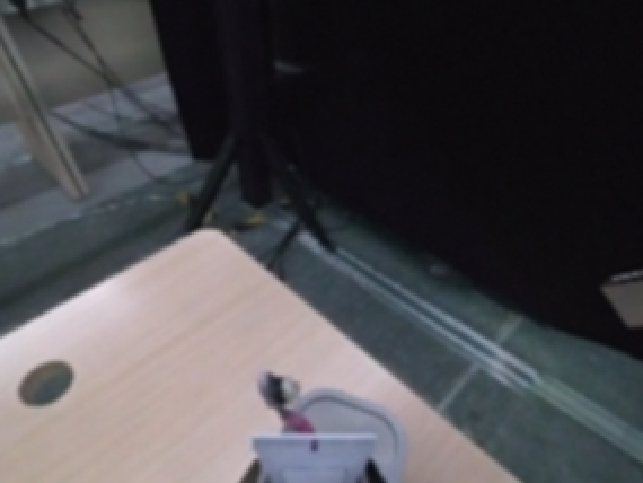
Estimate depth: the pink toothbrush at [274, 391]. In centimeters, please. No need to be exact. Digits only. 19
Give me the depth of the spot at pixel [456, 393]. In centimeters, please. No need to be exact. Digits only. 98
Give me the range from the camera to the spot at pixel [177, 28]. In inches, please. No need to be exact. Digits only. 47
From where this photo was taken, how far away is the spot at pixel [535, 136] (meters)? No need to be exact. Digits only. 1.14
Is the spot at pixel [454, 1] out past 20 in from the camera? Yep
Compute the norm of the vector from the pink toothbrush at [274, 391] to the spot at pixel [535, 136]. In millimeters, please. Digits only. 1171
